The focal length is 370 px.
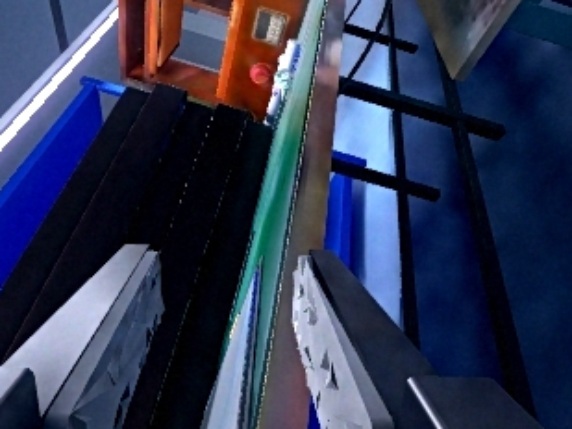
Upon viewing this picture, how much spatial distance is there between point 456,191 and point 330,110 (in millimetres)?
1353

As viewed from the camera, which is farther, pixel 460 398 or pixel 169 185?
pixel 169 185

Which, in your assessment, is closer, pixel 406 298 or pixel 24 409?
pixel 24 409

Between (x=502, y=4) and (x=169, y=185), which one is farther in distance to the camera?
(x=502, y=4)

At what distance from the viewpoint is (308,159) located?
207 millimetres

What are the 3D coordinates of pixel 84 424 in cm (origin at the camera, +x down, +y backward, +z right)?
(1.9, -3.1, -1.8)

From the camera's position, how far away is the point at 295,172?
0.202 metres

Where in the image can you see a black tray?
[156,209]

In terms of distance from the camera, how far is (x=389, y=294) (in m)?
1.715

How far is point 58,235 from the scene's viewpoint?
0.337 meters

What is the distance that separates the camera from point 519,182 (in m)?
1.170

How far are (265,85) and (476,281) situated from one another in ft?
2.974

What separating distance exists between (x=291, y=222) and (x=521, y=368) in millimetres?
818

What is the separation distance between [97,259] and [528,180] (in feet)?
3.871

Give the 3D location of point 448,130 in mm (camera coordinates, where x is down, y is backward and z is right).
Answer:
(-351, -1644, 657)

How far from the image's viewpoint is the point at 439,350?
128.3 centimetres

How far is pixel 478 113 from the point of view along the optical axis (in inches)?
57.95

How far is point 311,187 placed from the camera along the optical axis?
196 millimetres
